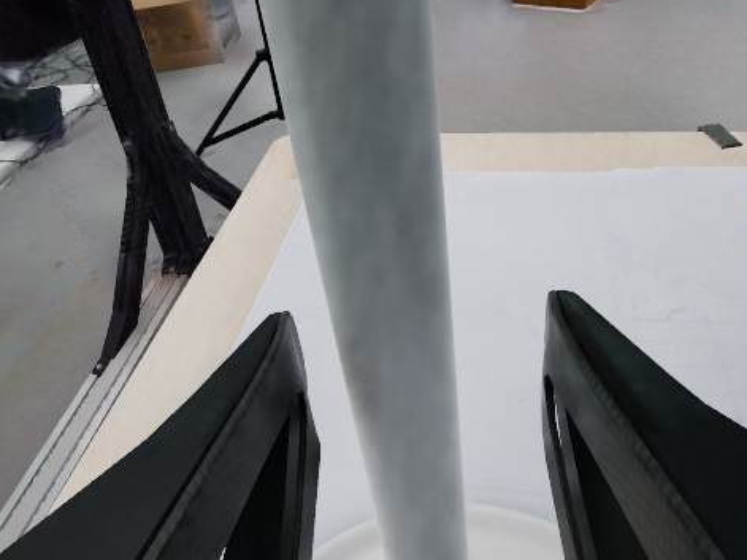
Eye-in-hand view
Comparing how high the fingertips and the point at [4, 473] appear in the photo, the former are higher.
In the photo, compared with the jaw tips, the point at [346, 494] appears lower.
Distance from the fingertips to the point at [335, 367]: 333 millimeters.
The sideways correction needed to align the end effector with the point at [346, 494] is 30 millimeters left.
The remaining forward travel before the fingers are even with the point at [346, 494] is 131 millimeters.
